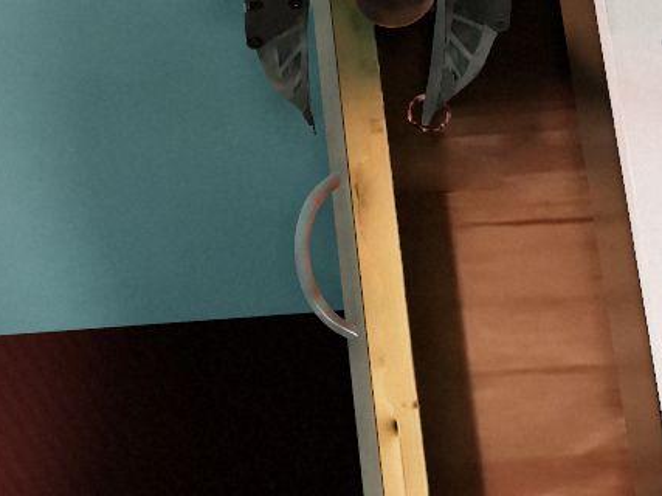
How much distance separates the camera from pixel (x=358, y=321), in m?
About 1.17 m.
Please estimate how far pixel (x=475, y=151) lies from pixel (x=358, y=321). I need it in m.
About 0.15 m.
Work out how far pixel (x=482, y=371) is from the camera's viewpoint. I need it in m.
About 1.23 m.
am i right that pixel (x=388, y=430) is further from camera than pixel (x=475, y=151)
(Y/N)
N.
